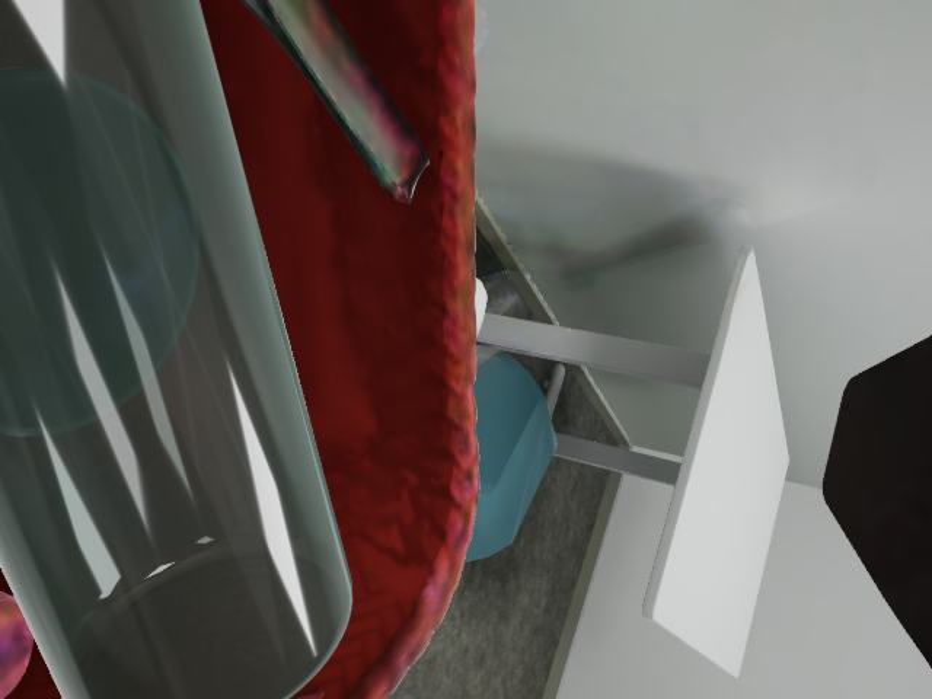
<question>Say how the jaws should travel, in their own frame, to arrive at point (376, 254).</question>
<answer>2.1 centimetres left, 5.2 centimetres down and 18.0 centimetres forward</answer>
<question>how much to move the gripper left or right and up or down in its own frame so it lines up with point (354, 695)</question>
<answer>2.6 centimetres left and 16.1 centimetres down</answer>
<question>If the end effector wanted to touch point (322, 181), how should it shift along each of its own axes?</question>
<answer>3.6 centimetres left, 3.1 centimetres down and 18.5 centimetres forward</answer>
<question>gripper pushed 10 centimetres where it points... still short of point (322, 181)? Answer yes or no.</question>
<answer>yes</answer>
